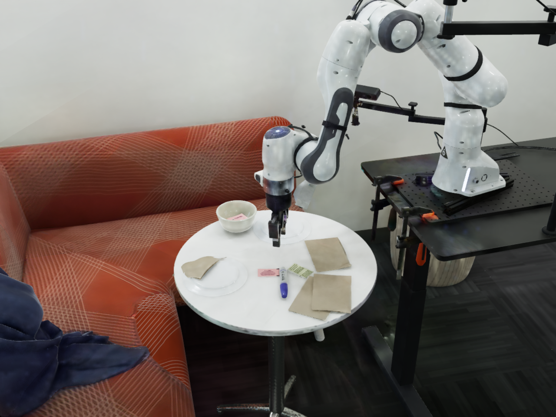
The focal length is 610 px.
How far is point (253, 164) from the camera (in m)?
2.62
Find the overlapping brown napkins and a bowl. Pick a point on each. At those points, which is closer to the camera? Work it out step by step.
Overlapping brown napkins: pixel (340, 293), depth ≈ 169.2 cm
Bowl: pixel (236, 226), depth ≈ 192.7 cm
Compare the depths: 169.2 < 192.7
Closer: overlapping brown napkins
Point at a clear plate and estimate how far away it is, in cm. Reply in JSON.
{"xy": [231, 270], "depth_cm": 177.8}
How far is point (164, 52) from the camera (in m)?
2.48
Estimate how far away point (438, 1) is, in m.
2.63
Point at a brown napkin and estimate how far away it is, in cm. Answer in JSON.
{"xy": [330, 258], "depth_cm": 184.0}
